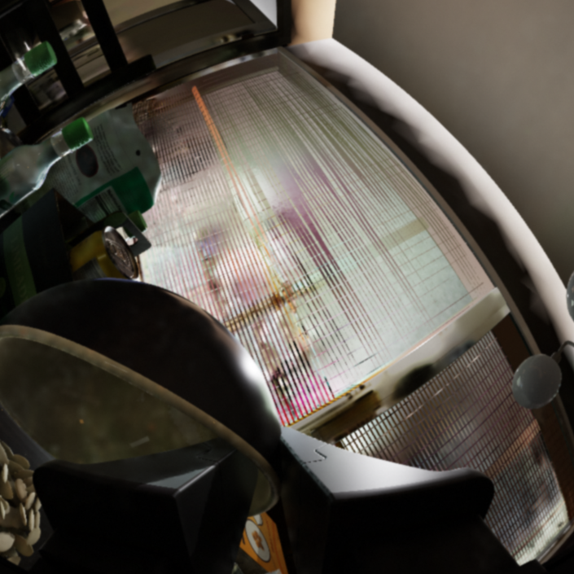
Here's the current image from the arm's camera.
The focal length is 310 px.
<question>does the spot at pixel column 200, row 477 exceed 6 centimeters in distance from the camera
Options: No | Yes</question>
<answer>No</answer>
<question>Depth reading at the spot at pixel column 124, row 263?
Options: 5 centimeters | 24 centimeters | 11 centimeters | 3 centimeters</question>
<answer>24 centimeters</answer>
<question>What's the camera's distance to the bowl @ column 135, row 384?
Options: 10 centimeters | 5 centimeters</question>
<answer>5 centimeters</answer>
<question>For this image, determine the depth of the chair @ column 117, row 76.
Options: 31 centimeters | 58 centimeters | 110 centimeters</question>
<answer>58 centimeters</answer>
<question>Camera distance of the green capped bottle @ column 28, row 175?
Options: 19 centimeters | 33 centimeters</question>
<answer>19 centimeters</answer>
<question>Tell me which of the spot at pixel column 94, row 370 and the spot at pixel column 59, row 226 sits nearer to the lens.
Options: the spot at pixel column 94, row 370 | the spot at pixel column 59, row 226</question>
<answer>the spot at pixel column 94, row 370</answer>
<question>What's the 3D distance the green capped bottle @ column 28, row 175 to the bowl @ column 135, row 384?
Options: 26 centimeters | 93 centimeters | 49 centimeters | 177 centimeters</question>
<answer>26 centimeters</answer>
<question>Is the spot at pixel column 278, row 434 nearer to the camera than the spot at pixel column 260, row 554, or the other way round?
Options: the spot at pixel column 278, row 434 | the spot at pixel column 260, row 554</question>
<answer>the spot at pixel column 278, row 434</answer>
